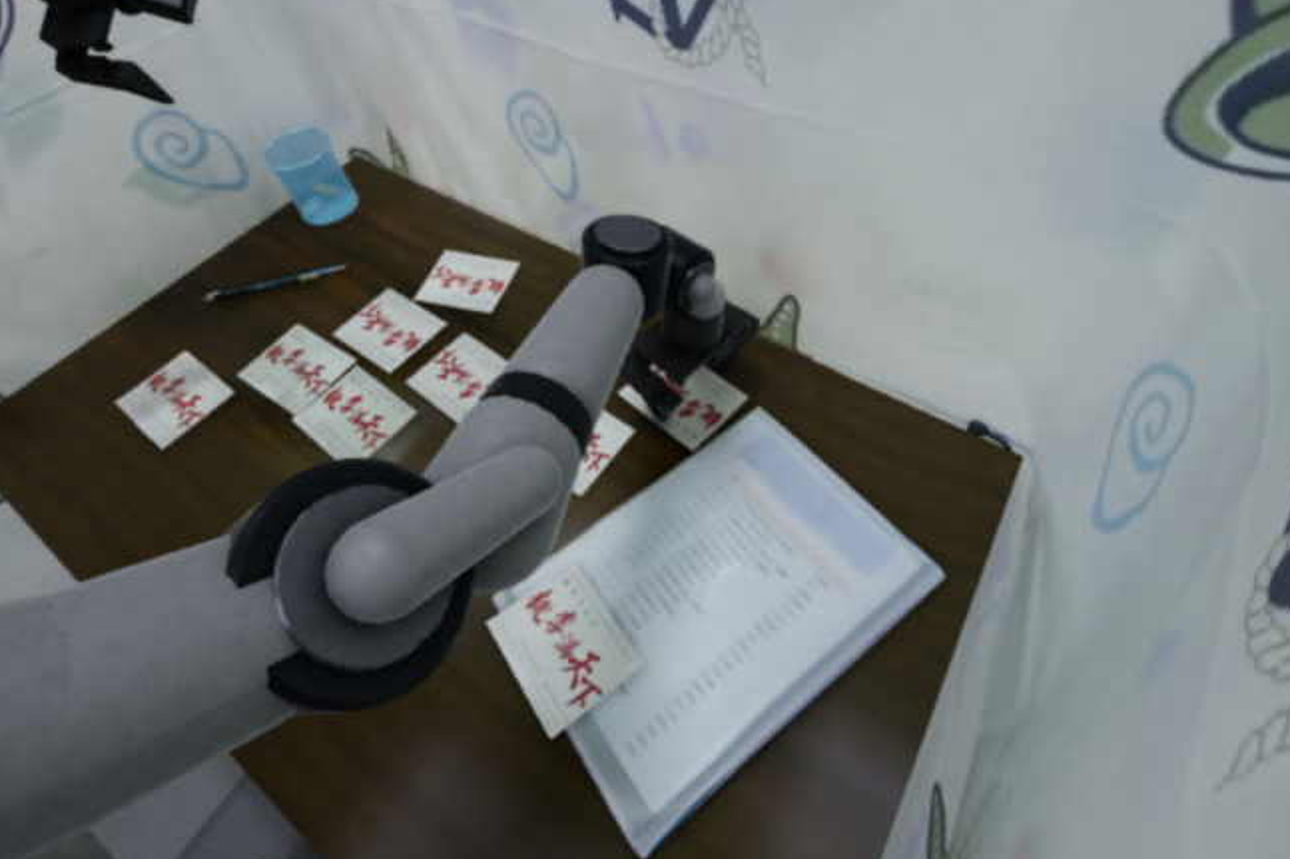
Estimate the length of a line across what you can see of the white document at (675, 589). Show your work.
Actual span: about 22.7 cm
Edge pixels: (606, 514), (794, 717)
Span in pixels = sqrt((794 - 606)^2 + (717 - 514)^2) = 277 px
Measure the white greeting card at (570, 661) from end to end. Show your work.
Actual span: about 10.6 cm
Edge pixels: (526, 596), (598, 702)
Span in pixels = sqrt((598 - 526)^2 + (702 - 596)^2) = 128 px
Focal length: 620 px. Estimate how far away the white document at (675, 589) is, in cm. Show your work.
Depth = focal length * actual span / span in pixels = 620 * 22.7 / 277 = 50.8 cm
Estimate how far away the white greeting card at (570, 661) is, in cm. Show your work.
Depth = focal length * actual span / span in pixels = 620 * 10.6 / 128 = 51.3 cm
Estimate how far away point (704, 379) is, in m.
0.678
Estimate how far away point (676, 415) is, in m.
0.653
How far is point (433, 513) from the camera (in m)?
0.223
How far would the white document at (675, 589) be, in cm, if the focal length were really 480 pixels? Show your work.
Depth = focal length * actual span / span in pixels = 480 * 22.7 / 277 = 39.3 cm
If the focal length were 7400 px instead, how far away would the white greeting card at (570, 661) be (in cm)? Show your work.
Depth = focal length * actual span / span in pixels = 7400 * 10.6 / 128 = 612.8 cm
